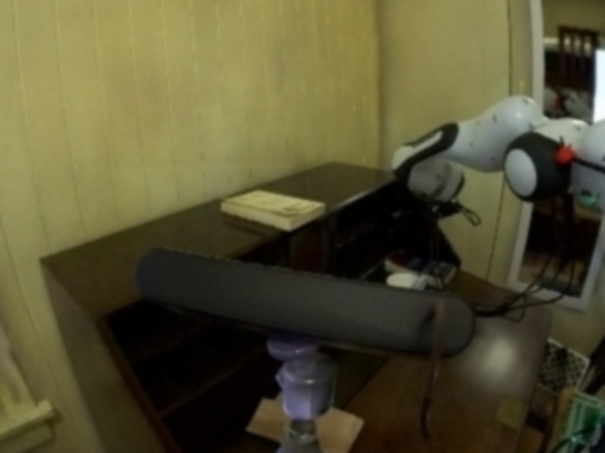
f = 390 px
the spot at (547, 217)-the spot at (175, 108) closer to camera: The spot at (175, 108).
Distance (the spot at (175, 108), the spot at (547, 217)): 134.2 cm.
the spot at (330, 368) observed depth: 19.4 cm.
the spot at (168, 423) ↔ the spot at (330, 368) distance: 54.4 cm.
